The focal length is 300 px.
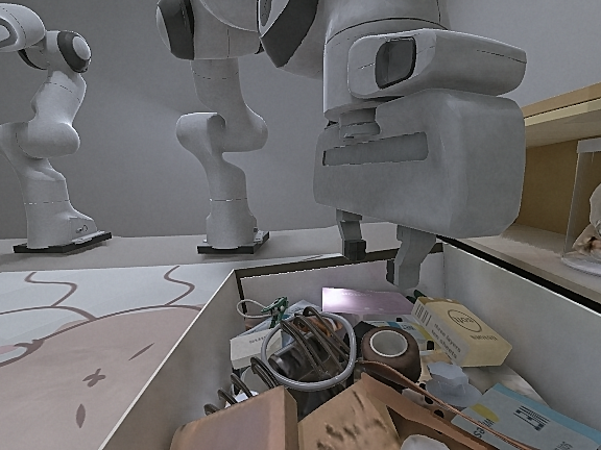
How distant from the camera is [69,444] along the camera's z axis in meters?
0.281

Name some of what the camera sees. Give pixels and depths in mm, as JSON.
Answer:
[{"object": "light grey ring", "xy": [343, 376], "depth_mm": 225}, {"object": "pink packet", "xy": [395, 302], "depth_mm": 340}, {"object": "yellow pocket tissue pack", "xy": [459, 323], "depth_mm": 264}, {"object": "green peg", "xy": [278, 301], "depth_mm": 335}]

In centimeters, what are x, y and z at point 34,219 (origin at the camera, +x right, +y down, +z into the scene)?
(-82.0, -1.8, 94.9)

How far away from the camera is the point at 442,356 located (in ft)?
0.830

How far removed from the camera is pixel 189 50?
0.543 m

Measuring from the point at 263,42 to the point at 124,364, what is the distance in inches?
16.29

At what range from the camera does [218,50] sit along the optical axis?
561 mm

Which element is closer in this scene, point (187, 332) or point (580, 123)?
point (187, 332)

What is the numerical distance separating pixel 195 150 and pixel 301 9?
68.6 cm

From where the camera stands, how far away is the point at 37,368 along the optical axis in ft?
1.289

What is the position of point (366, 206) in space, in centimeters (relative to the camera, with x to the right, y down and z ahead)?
(4.9, -1.3, 21.3)

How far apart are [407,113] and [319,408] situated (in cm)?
18.6

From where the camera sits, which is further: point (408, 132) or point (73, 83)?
point (73, 83)

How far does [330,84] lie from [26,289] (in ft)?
2.701

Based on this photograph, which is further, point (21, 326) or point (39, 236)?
point (39, 236)

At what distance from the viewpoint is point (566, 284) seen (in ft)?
1.542

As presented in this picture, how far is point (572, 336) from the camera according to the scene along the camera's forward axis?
0.637 ft

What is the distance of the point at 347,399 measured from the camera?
200 millimetres
